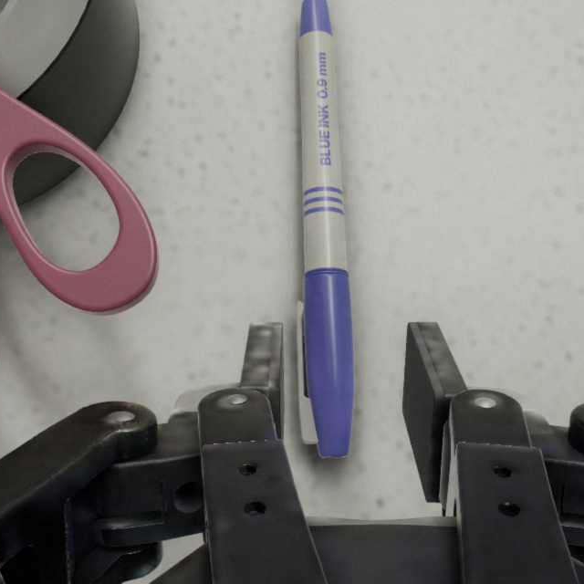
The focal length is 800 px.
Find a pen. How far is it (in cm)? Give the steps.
Position in the image: (321, 214)
Edges: (302, 136), (338, 134)
Apparent size = √((338 - 302)² + (136 - 134)²) = 36 px
Physical size ≈ 1.0 cm
Distance from the camera = focal length × physical size / apparent size = 800 × 1.0 / 36 = 22.2 cm
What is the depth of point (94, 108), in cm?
22.4
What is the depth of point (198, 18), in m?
0.250
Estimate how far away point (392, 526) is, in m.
0.103
